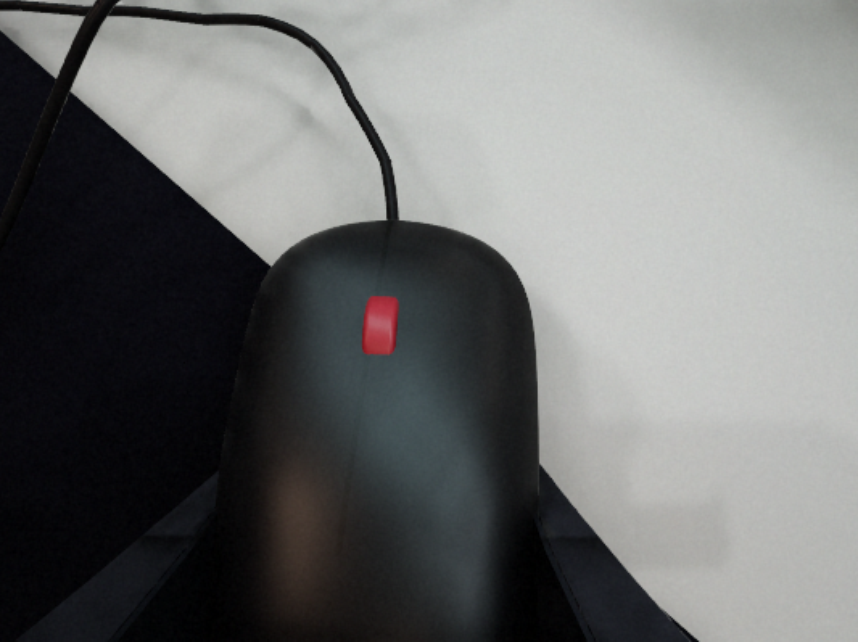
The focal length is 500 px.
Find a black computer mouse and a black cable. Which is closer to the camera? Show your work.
Black computer mouse: pixel (404, 539), depth ≈ 7.5 cm
Black cable: pixel (90, 29), depth ≈ 9.7 cm
Depths: 7.5 < 9.7
Closer to the camera: black computer mouse
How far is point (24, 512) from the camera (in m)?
0.121
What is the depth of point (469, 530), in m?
0.076
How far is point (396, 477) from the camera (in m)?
0.078
